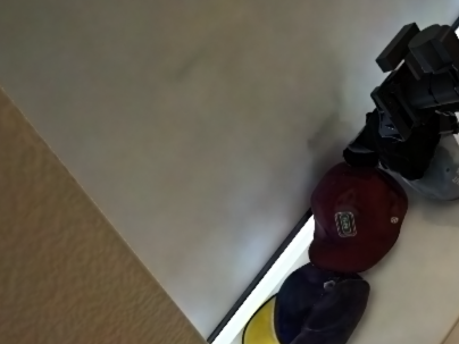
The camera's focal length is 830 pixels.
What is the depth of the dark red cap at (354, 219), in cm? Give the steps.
Actual size: about 17.0 cm
Edge pixels: (312, 211), (400, 228)
Size in the image = sqrt((400 - 312)^2 + (228 - 211)^2) = 90 px
Depth = focal length * actual size / size in the image = 830 * 17.0 / 90 = 156.8 cm
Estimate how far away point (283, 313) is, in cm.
149.5
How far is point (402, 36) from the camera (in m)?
1.302
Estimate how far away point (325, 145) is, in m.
1.624
